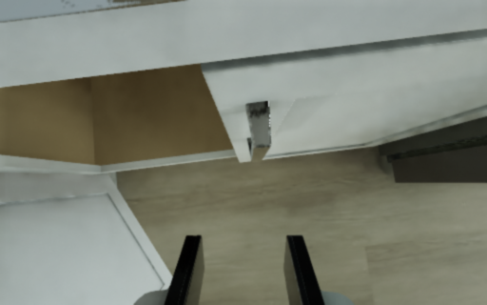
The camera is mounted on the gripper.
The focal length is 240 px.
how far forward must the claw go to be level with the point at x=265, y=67 32 mm
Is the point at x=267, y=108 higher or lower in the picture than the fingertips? higher
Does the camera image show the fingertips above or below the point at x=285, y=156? below
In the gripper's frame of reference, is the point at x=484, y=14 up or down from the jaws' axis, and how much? up: 100 mm
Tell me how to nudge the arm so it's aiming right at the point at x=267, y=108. right: 16 mm, up: 53 mm
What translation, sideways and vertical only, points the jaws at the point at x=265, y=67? right: 10 mm, up: 81 mm
